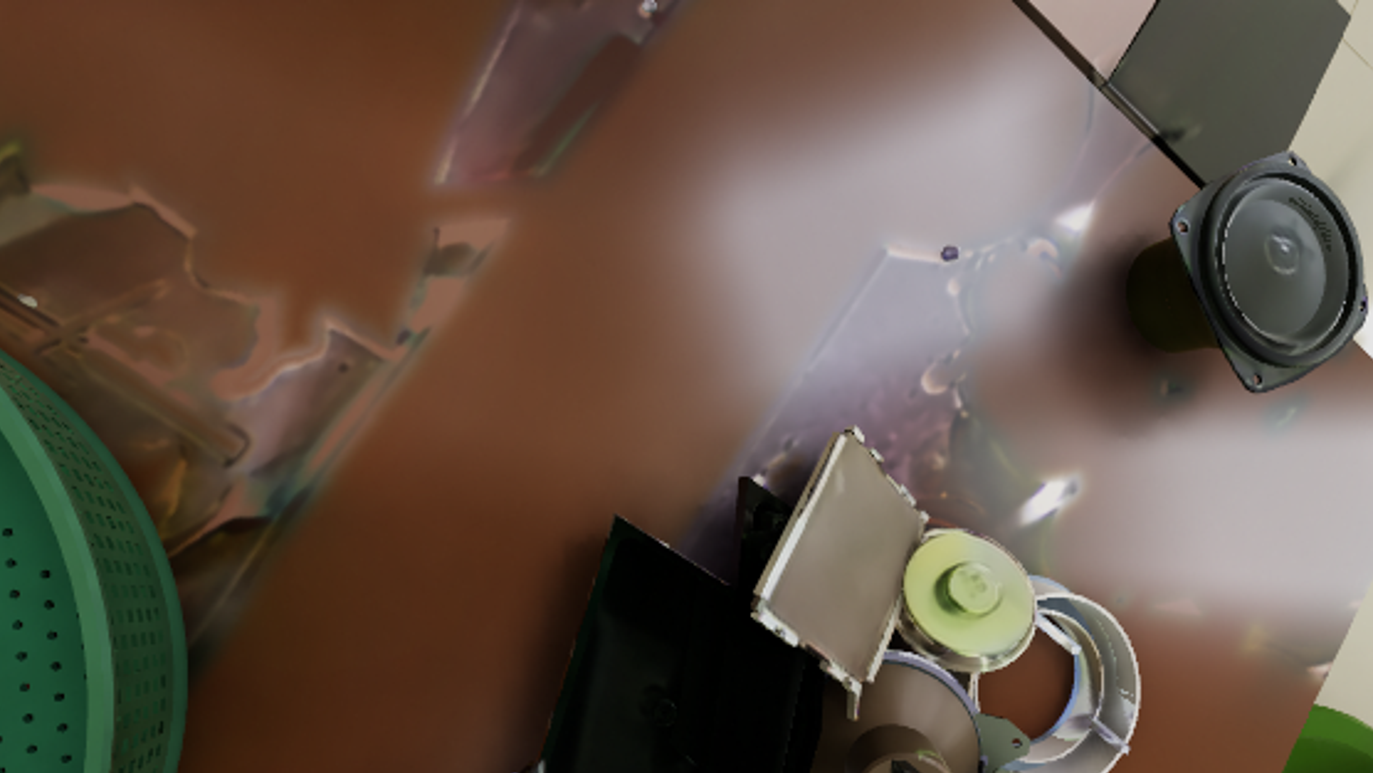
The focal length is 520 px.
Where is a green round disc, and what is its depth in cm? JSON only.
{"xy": [961, 584], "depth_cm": 18.7}
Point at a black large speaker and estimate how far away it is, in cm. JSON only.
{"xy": [1300, 282], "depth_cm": 20.5}
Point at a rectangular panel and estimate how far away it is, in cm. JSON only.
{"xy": [850, 581], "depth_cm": 18.0}
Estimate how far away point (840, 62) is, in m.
0.212
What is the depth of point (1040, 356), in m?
0.226
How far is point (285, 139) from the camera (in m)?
0.173
